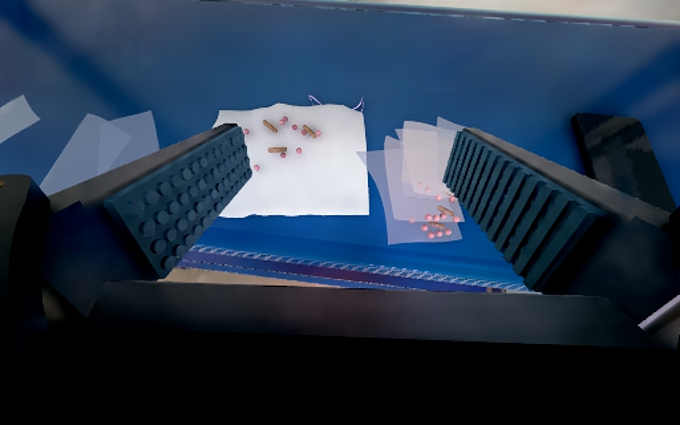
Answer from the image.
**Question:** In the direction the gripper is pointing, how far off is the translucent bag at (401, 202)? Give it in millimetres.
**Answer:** approx. 81 millimetres

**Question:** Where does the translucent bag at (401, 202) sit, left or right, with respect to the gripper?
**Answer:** right

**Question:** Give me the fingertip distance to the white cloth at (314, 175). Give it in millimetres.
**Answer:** approx. 139 millimetres

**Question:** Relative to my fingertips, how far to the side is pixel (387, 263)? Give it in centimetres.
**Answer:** right 3.9 centimetres

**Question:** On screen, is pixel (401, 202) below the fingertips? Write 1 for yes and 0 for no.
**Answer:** 1

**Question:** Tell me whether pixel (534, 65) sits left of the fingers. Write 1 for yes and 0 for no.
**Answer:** 0

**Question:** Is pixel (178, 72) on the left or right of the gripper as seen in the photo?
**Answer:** left

